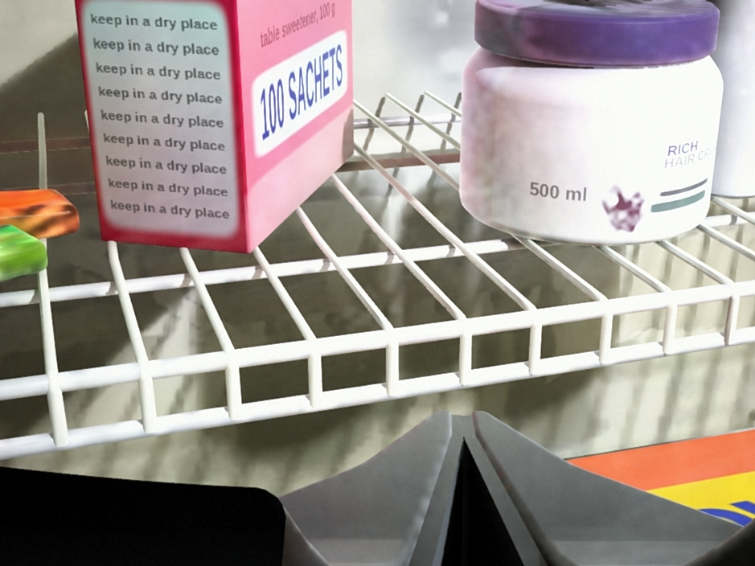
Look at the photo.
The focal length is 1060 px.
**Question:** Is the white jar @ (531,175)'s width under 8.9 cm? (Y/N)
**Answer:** Y

